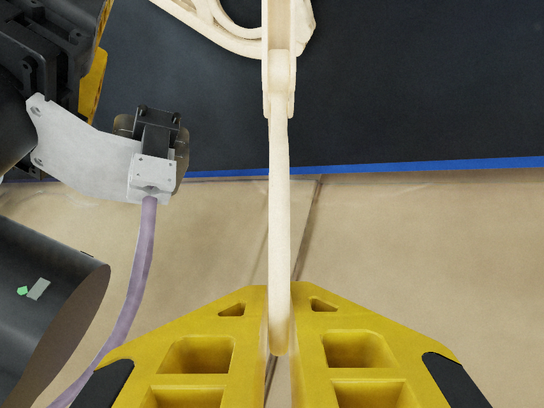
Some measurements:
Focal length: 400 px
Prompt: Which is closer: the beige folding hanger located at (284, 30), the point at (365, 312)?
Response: the point at (365, 312)

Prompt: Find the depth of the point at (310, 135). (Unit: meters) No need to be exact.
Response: roughly 0.37 meters

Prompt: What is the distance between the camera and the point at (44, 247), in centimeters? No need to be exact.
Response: roughly 15 centimeters

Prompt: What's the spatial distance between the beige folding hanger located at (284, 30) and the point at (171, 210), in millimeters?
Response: roughly 349 millimeters

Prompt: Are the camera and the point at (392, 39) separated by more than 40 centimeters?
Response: no

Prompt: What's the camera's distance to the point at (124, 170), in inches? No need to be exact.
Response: roughly 8 inches

